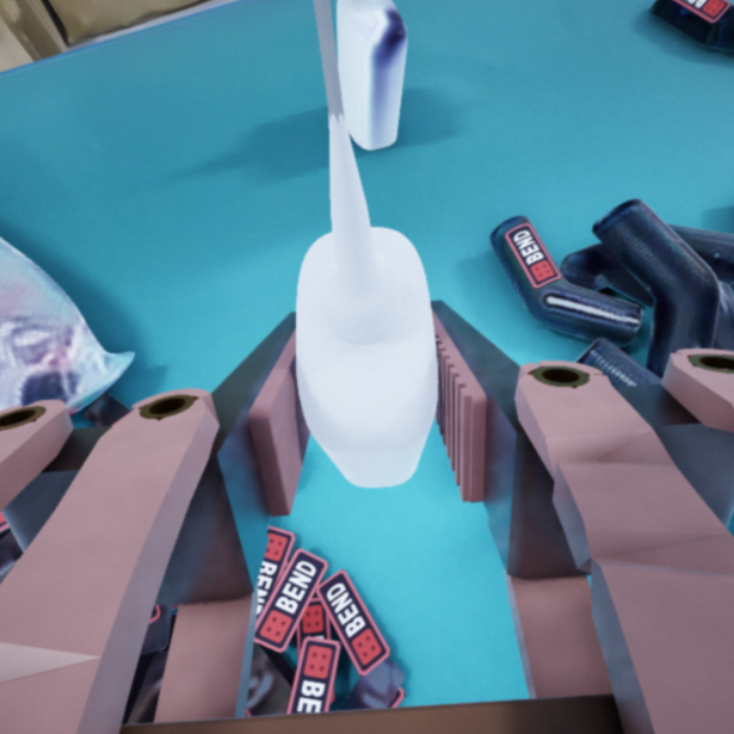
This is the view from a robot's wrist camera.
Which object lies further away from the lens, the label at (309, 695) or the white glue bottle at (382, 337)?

The label

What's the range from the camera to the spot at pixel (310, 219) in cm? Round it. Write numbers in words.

Twenty-three centimetres

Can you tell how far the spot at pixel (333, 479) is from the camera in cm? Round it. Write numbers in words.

Eighteen centimetres

